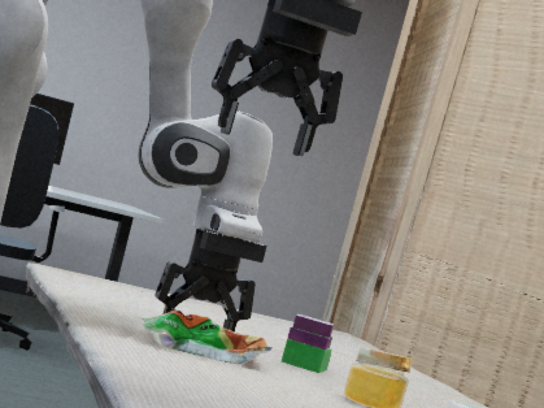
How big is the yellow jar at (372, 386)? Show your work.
Real size ≈ 8.1 cm
Edge pixels: (346, 381), (404, 393)
Size in the image = √((404 - 346)² + (393 - 381)²) = 59 px
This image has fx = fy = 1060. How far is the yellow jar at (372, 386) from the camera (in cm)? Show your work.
Depth = focal length · real size / size in the image = 1060 · 8.1 / 59 = 145.5 cm
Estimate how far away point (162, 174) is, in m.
1.523
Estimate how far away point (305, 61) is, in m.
1.215
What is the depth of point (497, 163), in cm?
217.1
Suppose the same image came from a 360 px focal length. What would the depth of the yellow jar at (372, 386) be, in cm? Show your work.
Depth = focal length · real size / size in the image = 360 · 8.1 / 59 = 49.4 cm
